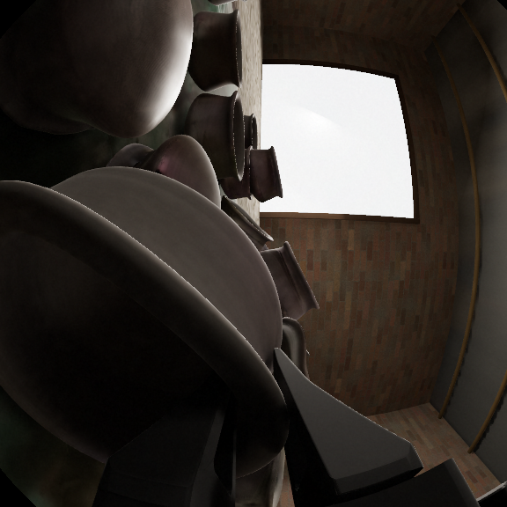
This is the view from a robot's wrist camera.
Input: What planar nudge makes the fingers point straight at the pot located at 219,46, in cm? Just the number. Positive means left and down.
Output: 5.0, -31.2
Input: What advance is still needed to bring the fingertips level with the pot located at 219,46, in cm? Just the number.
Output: 29.7
